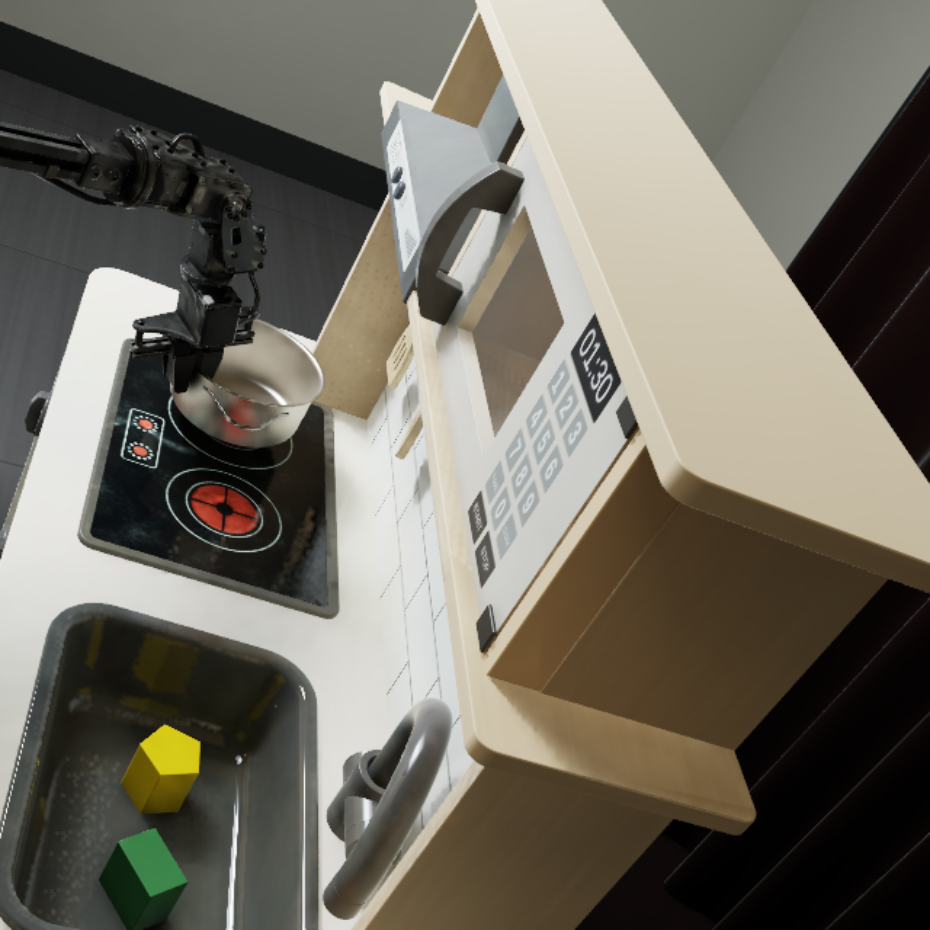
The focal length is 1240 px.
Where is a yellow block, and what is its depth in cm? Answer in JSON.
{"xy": [159, 788], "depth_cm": 76.0}
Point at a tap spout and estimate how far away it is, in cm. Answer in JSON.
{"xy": [374, 855], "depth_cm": 60.5}
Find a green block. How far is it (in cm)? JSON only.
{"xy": [153, 885], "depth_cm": 69.2}
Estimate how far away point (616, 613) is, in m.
0.469
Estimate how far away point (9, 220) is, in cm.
227.4
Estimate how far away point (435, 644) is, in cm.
80.6
